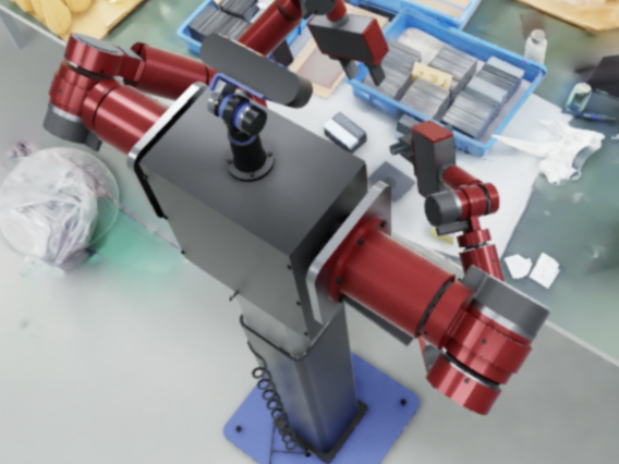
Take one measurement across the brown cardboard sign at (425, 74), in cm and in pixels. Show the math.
True size ≈ 9.2 cm
Edge pixels: (412, 71), (450, 82)
Size in the image = √((450 - 412)² + (82 - 71)²) = 40 px
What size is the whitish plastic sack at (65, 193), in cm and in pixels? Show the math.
True size ≈ 40.9 cm
Edge pixels: (13, 246), (99, 160)
Size in the image = √((99 - 13)² + (246 - 160)²) = 122 px
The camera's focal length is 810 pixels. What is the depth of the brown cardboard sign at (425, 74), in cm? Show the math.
Depth = focal length × true size / size in the image = 810 × 9.2 / 40 = 186.3 cm
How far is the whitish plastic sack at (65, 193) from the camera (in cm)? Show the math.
Depth = focal length × true size / size in the image = 810 × 40.9 / 122 = 271.5 cm
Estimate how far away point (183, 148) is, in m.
1.199
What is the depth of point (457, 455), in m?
2.230
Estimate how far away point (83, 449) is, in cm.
238.0
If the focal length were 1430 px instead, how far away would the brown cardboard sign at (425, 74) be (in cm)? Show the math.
Depth = focal length × true size / size in the image = 1430 × 9.2 / 40 = 328.9 cm
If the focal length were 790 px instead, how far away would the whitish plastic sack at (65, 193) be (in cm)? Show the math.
Depth = focal length × true size / size in the image = 790 × 40.9 / 122 = 264.8 cm
